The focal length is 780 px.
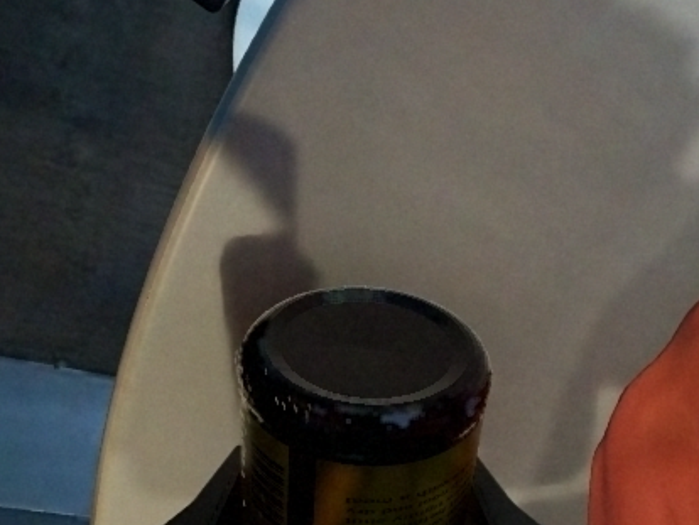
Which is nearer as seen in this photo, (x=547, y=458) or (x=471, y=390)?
(x=471, y=390)

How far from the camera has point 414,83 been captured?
201 millimetres

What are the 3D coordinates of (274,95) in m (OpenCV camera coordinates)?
(-0.019, -0.041, 0.194)

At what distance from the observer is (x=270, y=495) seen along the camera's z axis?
14.5 cm

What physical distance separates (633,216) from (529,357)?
5.4 cm

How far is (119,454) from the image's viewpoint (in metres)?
0.229

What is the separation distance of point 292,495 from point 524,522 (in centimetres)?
4.4

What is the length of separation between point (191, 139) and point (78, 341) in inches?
16.70

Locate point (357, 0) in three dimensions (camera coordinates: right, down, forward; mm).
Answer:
(2, -63, 189)

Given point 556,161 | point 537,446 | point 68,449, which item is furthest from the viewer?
point 68,449

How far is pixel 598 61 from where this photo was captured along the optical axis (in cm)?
21.1

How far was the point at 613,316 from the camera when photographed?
0.822ft

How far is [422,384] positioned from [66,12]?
1.154 metres

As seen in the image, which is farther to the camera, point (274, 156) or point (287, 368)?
point (274, 156)

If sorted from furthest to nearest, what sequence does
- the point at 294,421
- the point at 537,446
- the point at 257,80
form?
1. the point at 537,446
2. the point at 257,80
3. the point at 294,421

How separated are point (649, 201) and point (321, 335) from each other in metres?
0.129

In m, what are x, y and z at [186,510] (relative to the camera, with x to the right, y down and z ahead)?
(-0.032, 0.048, 0.151)

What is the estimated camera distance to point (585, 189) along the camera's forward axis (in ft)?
0.746

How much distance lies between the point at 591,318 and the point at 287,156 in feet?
0.373

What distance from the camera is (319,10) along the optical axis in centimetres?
18.8

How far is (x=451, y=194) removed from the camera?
218 mm

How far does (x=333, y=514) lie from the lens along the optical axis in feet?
0.457

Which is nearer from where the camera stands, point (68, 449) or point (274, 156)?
point (274, 156)
